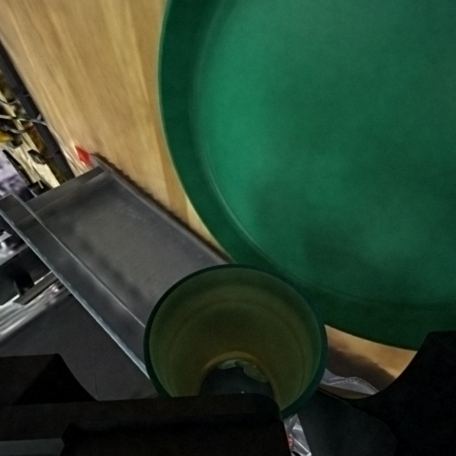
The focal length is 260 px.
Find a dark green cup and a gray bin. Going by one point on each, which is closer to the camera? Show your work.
Dark green cup: pixel (294, 330), depth ≈ 13.0 cm
Gray bin: pixel (107, 224), depth ≈ 26.9 cm
Comparison: 13.0 < 26.9
Closer to the camera: dark green cup
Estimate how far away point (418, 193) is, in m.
0.098
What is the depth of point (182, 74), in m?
0.127
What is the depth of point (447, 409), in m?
0.046
